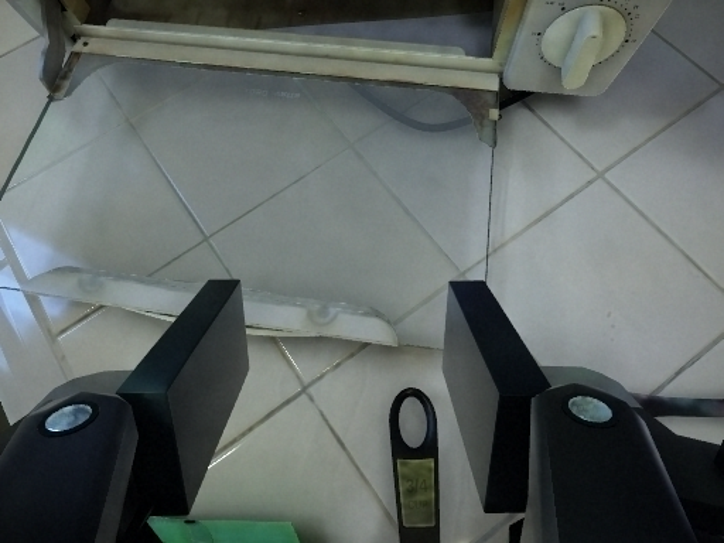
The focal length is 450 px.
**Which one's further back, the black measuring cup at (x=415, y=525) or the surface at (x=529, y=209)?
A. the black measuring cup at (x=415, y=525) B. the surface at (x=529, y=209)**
B. the surface at (x=529, y=209)

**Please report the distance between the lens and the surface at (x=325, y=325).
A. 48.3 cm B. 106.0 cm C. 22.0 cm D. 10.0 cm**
C. 22.0 cm

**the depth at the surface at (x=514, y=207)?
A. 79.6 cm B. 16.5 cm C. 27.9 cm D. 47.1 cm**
C. 27.9 cm

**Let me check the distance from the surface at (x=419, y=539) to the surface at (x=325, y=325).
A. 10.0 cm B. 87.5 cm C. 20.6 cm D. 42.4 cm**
A. 10.0 cm

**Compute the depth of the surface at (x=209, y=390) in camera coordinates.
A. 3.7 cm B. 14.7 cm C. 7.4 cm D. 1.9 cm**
C. 7.4 cm

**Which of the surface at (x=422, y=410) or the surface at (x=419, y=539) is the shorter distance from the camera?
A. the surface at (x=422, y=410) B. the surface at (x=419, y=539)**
B. the surface at (x=419, y=539)

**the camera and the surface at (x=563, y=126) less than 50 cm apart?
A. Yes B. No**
A. Yes

